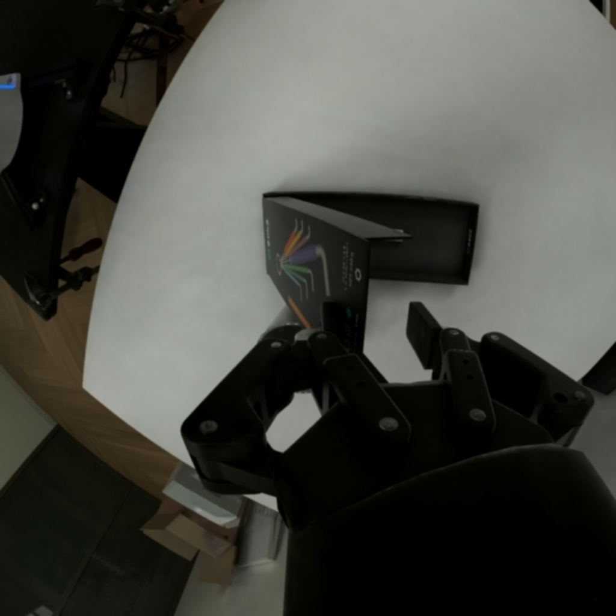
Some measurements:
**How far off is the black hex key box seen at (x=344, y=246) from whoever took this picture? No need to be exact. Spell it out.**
fourteen centimetres

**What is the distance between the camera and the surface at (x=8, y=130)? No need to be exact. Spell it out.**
twenty-four centimetres

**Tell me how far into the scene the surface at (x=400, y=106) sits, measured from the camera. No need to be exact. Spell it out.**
twenty-nine centimetres

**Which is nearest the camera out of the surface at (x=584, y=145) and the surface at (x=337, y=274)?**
the surface at (x=337, y=274)

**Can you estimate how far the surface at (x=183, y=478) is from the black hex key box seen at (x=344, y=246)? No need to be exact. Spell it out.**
one hundred forty-four centimetres

